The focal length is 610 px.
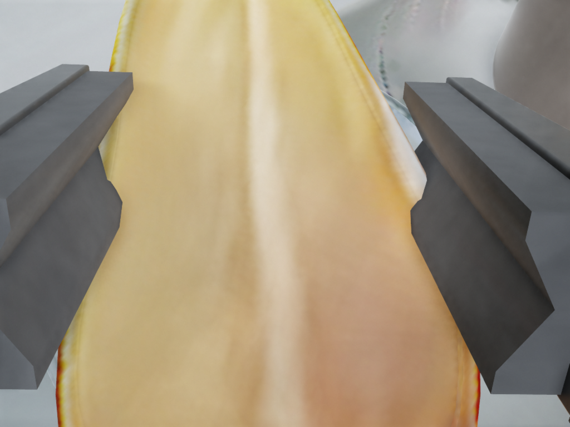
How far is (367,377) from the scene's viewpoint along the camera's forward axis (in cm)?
8.9

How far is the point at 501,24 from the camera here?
0.309 meters

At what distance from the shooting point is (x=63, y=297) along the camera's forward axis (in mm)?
71

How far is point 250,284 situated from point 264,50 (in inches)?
1.90

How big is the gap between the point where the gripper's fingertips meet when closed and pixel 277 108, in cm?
0.5

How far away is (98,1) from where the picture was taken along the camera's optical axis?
29.9 centimetres

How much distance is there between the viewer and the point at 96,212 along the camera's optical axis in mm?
88

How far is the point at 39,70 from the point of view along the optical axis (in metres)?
0.283

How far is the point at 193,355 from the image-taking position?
0.296 feet

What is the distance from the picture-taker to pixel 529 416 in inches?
9.41

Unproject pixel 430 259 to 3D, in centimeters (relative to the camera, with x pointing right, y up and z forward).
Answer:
(2.1, -0.7, 8.7)

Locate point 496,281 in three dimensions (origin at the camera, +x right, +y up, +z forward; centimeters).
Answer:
(2.4, -0.8, 7.0)

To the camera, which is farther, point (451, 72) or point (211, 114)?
point (451, 72)

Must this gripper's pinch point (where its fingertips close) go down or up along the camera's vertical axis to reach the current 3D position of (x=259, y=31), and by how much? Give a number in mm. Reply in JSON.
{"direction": "up", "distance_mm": 21}

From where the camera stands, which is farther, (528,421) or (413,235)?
(528,421)

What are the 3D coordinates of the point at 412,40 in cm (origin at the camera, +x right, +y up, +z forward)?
(6.3, 8.6, 30.2)

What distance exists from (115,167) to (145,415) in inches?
1.55

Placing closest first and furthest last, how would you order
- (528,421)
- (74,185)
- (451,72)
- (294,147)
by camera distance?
(74,185) < (294,147) < (528,421) < (451,72)

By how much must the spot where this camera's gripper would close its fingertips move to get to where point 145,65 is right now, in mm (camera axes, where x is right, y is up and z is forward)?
(-23, 12, 1)

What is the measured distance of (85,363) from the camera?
0.279ft

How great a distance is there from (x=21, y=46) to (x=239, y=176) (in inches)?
9.02

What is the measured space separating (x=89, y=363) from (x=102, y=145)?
35mm

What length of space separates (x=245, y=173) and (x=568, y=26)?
6.79 inches

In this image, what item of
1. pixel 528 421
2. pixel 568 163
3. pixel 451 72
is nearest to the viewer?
pixel 568 163

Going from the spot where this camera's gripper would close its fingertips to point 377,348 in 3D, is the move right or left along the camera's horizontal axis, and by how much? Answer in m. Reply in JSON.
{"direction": "right", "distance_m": 0.017}
